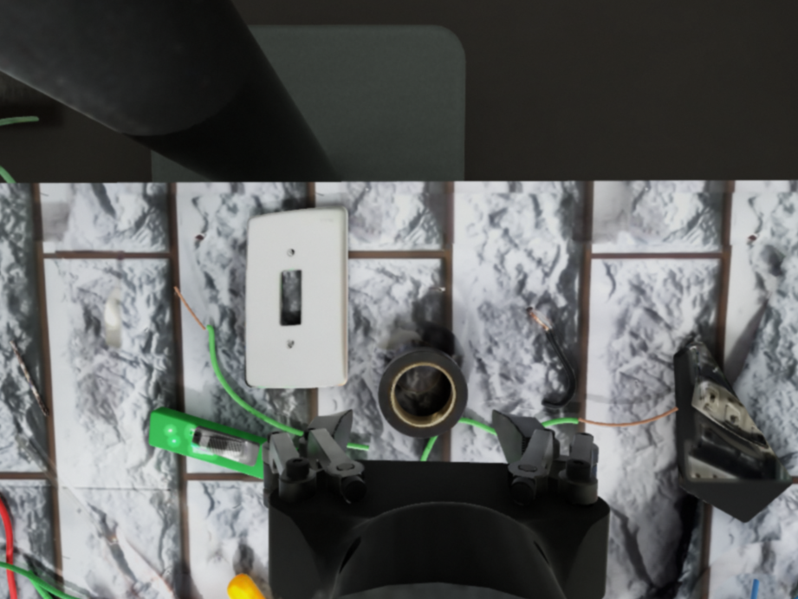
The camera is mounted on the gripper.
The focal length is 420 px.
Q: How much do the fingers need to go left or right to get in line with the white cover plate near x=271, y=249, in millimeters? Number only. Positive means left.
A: 97
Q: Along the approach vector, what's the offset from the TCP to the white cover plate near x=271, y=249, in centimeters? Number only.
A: 5.3
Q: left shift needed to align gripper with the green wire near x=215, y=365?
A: yes
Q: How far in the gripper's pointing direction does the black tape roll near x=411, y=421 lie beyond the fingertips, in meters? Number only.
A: 0.042
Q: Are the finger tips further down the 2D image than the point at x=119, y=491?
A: no
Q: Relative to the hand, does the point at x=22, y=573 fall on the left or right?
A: left
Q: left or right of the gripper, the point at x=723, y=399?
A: right
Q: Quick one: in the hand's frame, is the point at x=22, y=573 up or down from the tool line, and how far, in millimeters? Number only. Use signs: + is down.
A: 129
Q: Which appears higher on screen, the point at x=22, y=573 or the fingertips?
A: the fingertips
